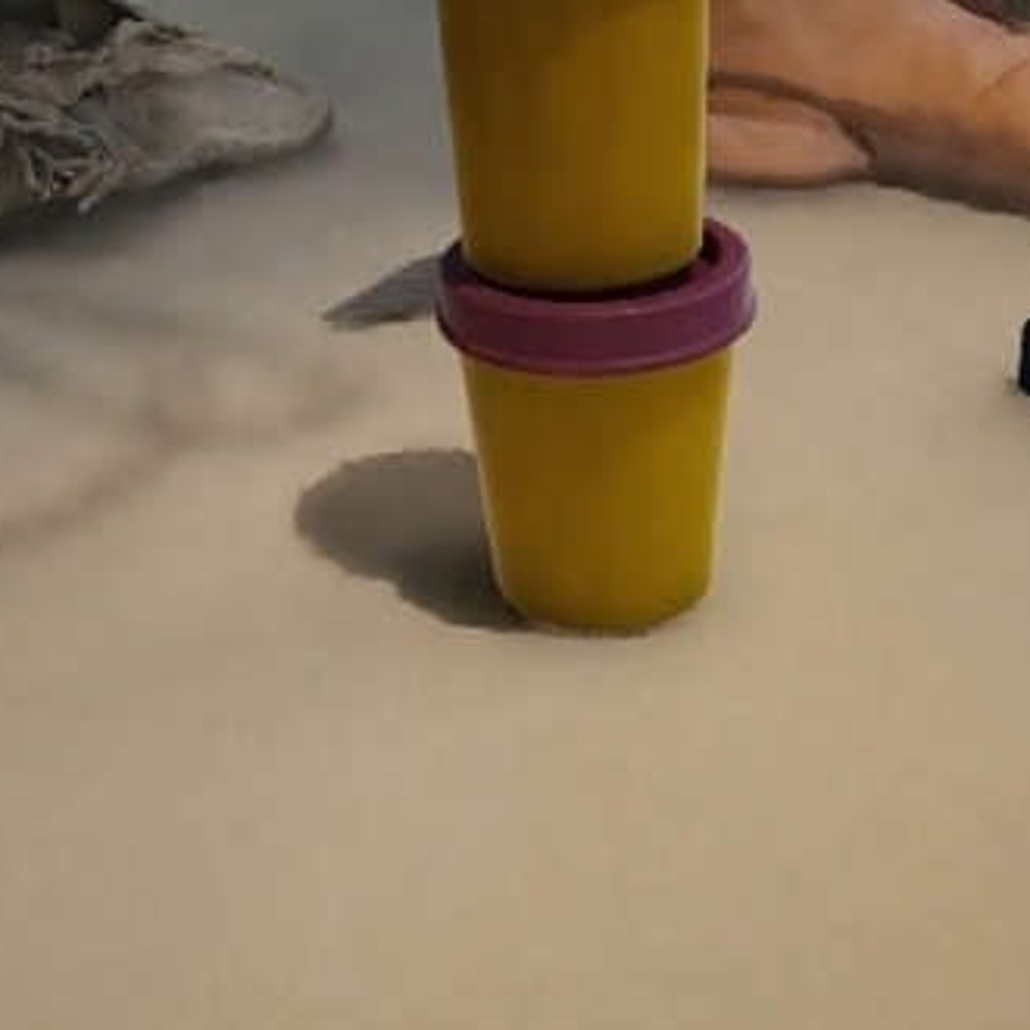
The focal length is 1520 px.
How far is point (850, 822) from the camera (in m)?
0.20
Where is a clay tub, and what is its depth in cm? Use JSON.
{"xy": [566, 92], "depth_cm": 20.2}
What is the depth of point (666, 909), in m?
0.19
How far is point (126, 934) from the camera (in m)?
0.19
